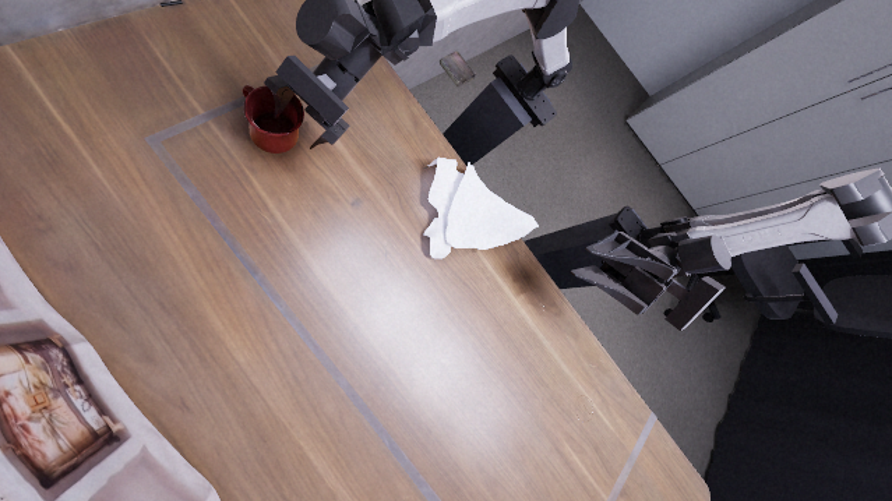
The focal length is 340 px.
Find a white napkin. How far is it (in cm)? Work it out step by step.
Pixel: (493, 215)
Edges: (468, 163), (485, 249)
Size in pixels = sqrt((485 - 468)^2 + (249 - 163)^2) = 88 px
Real size: about 18.1 cm
Depth = focal length * real size / size in pixels = 340 * 18.1 / 88 = 69.9 cm
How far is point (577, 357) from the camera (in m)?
0.728
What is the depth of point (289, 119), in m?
0.634
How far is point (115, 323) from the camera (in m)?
0.470
